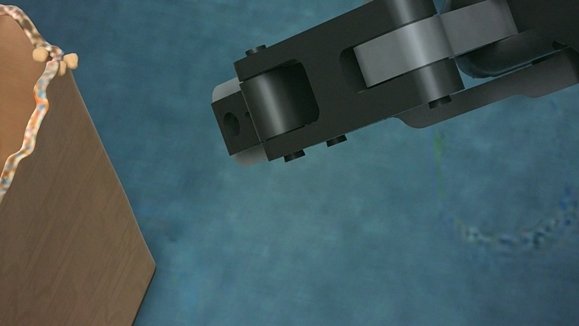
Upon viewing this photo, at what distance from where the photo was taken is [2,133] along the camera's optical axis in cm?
59.0

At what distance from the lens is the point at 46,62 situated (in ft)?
1.740

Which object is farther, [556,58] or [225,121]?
[225,121]

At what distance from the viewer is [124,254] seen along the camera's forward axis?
618mm

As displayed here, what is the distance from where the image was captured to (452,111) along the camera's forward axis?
43.3cm

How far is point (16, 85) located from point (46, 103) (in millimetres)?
50

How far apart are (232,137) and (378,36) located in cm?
7.6

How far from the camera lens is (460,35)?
39.8 cm

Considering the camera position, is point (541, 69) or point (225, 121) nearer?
point (541, 69)

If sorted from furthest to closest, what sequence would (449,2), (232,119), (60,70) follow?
(60,70)
(232,119)
(449,2)

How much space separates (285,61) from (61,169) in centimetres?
14.3

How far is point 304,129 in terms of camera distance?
0.417 meters

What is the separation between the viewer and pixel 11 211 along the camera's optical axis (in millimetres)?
505

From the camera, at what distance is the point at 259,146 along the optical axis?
0.472m

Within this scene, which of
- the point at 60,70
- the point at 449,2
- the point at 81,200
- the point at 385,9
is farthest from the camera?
the point at 81,200

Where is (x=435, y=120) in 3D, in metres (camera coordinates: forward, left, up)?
(0.434, -0.034, 0.010)

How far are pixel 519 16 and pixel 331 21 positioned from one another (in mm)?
41

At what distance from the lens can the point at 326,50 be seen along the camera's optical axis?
40.6 cm

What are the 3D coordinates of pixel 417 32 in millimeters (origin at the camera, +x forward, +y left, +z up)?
(389, -27, 27)

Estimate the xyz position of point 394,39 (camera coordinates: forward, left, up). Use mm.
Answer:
(391, -22, 26)

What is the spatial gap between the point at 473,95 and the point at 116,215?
197 mm

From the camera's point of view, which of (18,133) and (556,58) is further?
(18,133)

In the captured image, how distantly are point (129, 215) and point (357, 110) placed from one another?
0.219 metres
